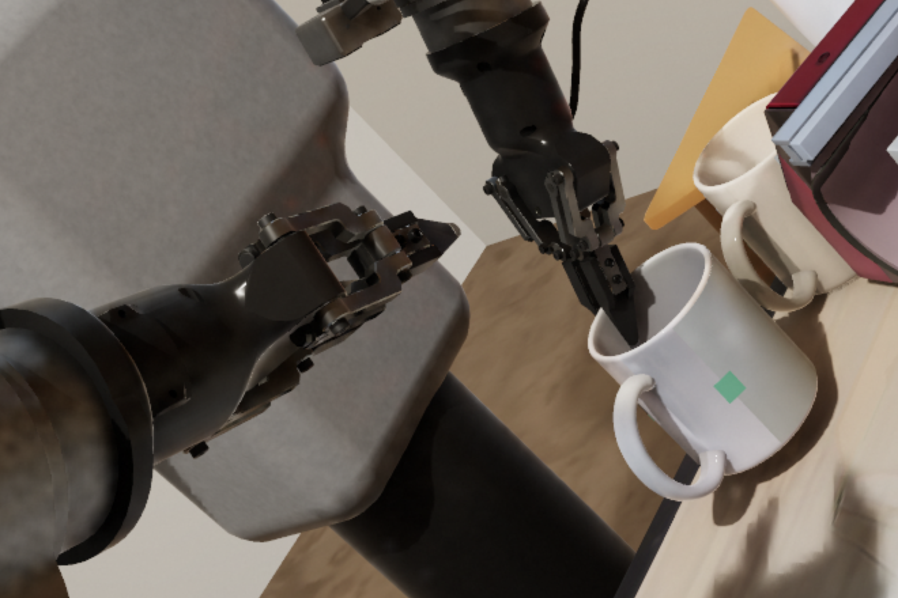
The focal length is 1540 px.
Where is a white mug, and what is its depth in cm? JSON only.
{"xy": [738, 383], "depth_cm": 79.8}
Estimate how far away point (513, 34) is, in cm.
80.6
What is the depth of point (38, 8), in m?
0.867
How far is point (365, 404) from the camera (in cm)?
94.7
